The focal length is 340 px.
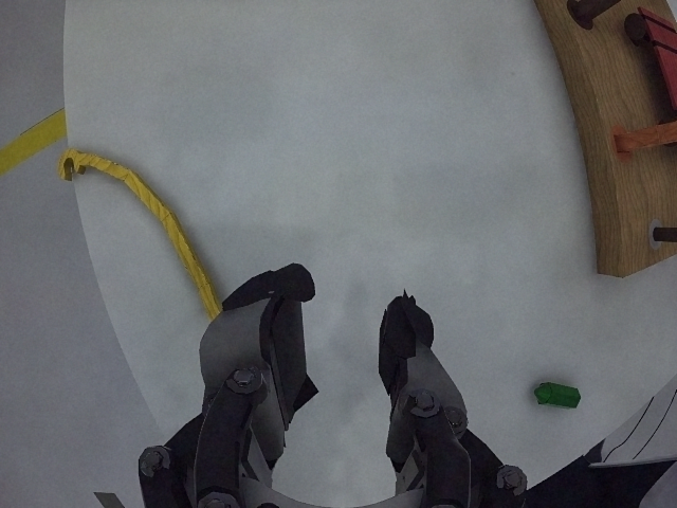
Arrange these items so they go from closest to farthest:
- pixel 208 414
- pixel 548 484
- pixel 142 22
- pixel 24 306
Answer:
pixel 208 414
pixel 142 22
pixel 548 484
pixel 24 306

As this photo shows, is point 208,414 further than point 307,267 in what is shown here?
No

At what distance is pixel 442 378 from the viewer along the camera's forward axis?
9.4cm

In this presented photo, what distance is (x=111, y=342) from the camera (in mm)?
823

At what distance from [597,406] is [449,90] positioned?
11.38 inches

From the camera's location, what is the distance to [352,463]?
19.6 centimetres

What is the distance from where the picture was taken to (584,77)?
170mm

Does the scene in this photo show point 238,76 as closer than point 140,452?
Yes

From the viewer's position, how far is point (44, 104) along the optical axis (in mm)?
733

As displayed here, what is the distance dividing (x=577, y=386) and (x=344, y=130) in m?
0.261

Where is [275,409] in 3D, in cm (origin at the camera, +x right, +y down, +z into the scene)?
(-1.8, 4.4, 8.9)

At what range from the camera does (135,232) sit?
173 millimetres

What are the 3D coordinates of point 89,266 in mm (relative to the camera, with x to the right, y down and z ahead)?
(-725, 35, 799)

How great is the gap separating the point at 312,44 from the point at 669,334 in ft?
1.377

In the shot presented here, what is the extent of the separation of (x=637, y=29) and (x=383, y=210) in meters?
0.264

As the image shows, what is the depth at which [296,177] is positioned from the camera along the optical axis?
181 mm

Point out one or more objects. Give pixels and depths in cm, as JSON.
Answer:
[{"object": "green hexagonal block", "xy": [560, 394], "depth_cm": 19.1}, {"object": "curved rod", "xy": [188, 253], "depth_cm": 16.9}, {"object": "curved orange beam", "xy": [665, 132], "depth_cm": 12.6}]

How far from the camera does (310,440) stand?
192 millimetres
